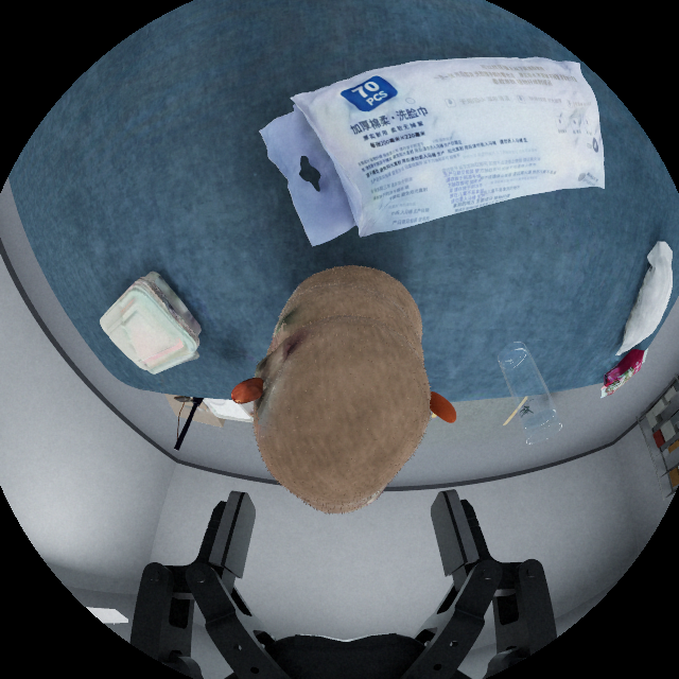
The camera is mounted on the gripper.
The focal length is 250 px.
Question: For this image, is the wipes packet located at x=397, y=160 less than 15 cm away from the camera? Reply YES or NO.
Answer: YES

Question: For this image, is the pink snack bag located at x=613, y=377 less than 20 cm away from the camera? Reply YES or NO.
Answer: NO

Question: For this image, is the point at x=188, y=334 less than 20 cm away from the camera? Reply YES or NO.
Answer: NO

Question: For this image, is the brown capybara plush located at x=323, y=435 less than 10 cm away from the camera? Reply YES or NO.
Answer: YES

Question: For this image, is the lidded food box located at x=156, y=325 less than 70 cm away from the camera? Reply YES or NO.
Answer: YES

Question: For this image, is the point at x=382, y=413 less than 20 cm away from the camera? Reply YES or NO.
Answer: YES

